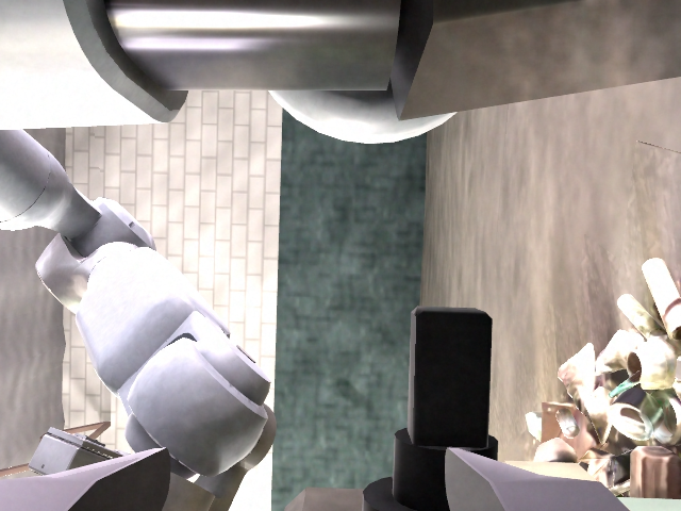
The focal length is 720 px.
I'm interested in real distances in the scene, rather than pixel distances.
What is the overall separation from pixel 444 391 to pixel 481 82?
0.17 meters

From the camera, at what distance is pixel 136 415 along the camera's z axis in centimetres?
47.4

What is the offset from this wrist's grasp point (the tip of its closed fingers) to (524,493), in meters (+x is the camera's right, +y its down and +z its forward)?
(0.024, -0.007, -0.038)

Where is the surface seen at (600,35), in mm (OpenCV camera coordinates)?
(88, -75, 244)

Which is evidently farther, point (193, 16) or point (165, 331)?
point (165, 331)

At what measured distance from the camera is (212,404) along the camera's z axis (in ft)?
1.53

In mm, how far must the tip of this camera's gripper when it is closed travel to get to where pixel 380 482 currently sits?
71

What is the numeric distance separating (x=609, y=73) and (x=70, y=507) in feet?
0.97

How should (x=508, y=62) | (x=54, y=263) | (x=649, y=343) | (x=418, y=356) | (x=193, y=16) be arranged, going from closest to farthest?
(x=418, y=356)
(x=193, y=16)
(x=508, y=62)
(x=54, y=263)
(x=649, y=343)

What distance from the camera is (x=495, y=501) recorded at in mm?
74

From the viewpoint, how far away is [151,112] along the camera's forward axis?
294 mm

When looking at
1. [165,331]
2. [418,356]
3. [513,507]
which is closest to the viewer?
[513,507]

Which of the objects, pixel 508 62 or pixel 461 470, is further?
pixel 508 62

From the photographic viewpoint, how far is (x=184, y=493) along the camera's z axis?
0.46m

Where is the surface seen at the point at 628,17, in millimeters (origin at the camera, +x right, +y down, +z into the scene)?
(91, -75, 227)

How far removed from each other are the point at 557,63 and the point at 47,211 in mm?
530

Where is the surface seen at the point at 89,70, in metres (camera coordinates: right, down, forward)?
(-0.081, -0.059, 0.231)

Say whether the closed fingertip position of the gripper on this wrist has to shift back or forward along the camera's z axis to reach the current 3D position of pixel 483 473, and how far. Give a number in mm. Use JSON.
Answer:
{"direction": "back", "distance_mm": 28}

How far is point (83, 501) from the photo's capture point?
7.4 cm

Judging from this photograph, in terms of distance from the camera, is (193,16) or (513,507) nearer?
(513,507)

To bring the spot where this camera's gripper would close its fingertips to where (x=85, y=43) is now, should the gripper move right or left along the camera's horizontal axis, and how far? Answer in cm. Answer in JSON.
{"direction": "left", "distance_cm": 7.2}

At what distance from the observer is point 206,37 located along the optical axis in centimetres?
23.8

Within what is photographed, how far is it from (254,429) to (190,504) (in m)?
0.06

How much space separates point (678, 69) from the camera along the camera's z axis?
324mm

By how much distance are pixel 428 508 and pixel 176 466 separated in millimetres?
357

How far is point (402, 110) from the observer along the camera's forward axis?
12.53 inches

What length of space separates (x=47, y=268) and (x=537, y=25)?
2.123 feet
